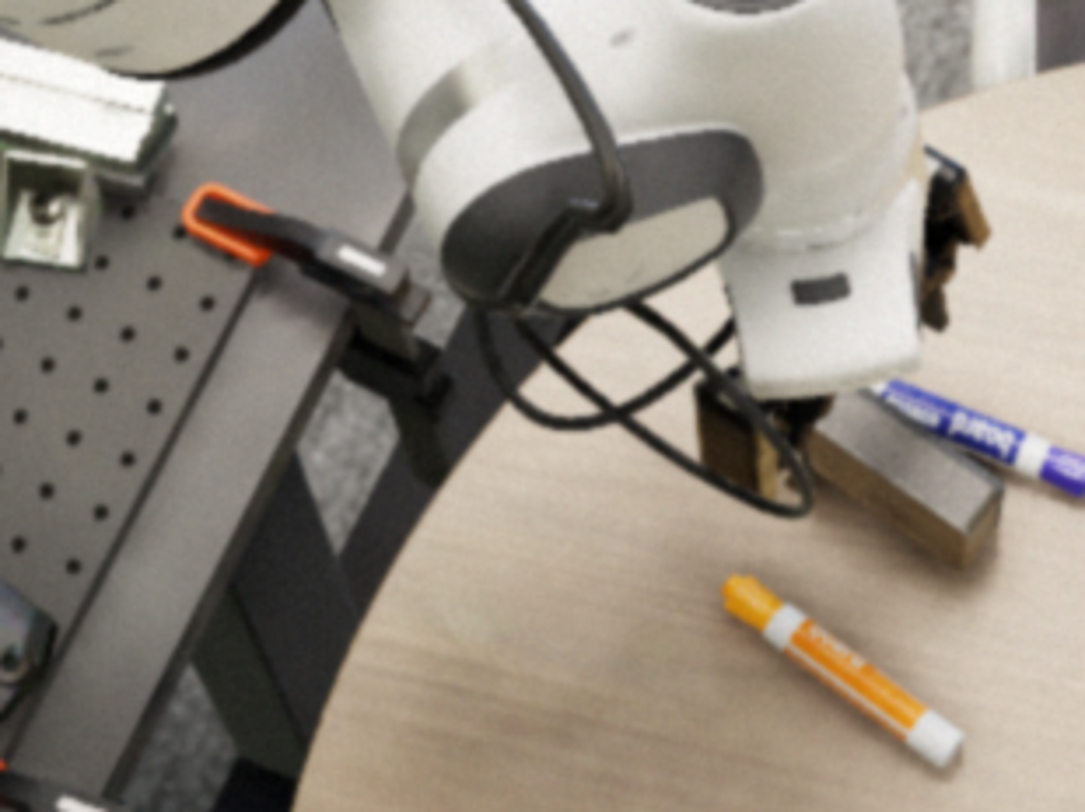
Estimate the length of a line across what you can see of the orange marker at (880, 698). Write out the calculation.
True size ~ 9.6 cm
Edges: (773, 617), (954, 753)
Apparent size = sqrt((954 - 773)**2 + (753 - 617)**2) = 226 px
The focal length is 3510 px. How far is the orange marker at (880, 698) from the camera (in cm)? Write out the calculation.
Distance from the camera = focal length * true size / apparent size = 3510 * 9.6 / 226 = 149.1 cm
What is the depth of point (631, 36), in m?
1.146
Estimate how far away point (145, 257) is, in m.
1.529
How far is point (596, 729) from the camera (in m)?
1.489
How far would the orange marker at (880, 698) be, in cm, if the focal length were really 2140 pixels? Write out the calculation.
Distance from the camera = focal length * true size / apparent size = 2140 * 9.6 / 226 = 90.9 cm
